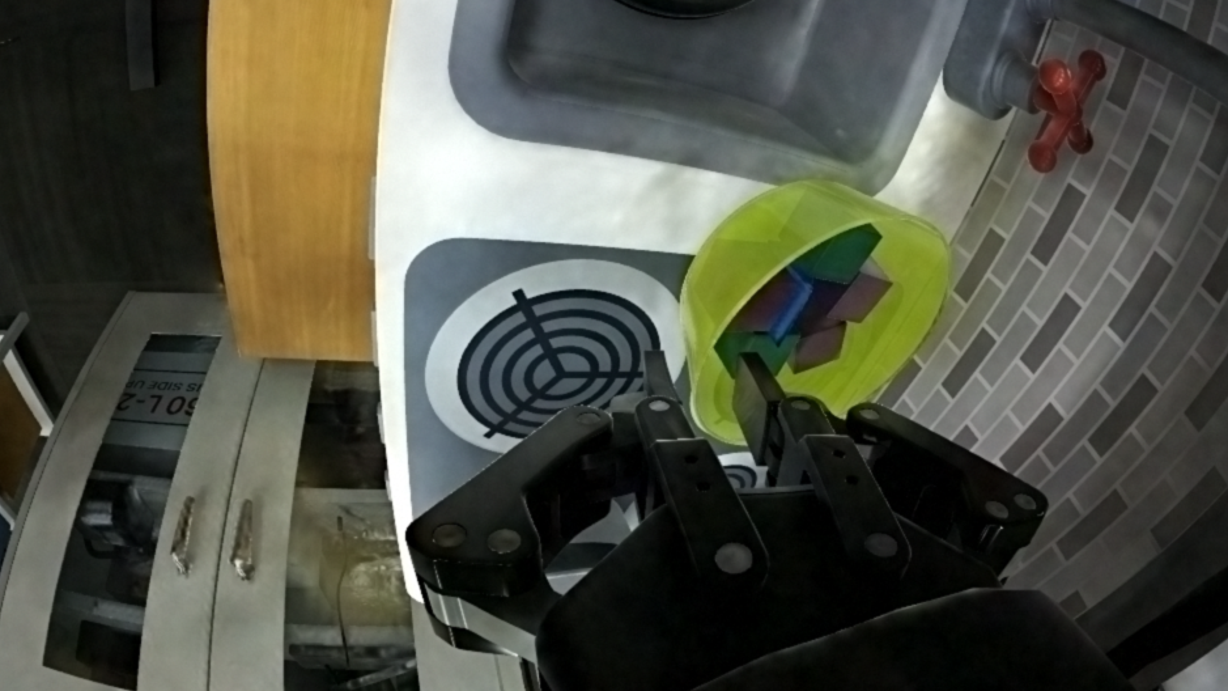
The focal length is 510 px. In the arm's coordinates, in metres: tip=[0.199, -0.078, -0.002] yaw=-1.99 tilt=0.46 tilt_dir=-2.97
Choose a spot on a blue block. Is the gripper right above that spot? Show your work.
Blue block: pixel (784, 322)
Spot straight below the gripper: (692, 367)
Gap right in the picture ≈ 0.042 m
Gap up in the picture ≈ 0.003 m
Picture right, in the arm's axes = (cos(yaw), sin(yaw)) = (cos(-1.99), sin(-1.99)) = (-0.407, -0.913)
Picture up, in the arm's axes = (-sin(yaw), cos(yaw)) = (0.913, -0.407)
Move = gap right · picture right + gap up · picture up = 0.042 · (-0.407, -0.913) + 0.003 · (0.913, -0.407) = (-0.014, -0.040) m
Target = tip + move = (0.199, -0.078) + (-0.014, -0.040) = (0.185, -0.118) m
Distance to move = √((-0.014)² + (-0.040)²) = 0.042 m
Lined up (within 0.02 m)? 0.042 ≥ 0.02, so no
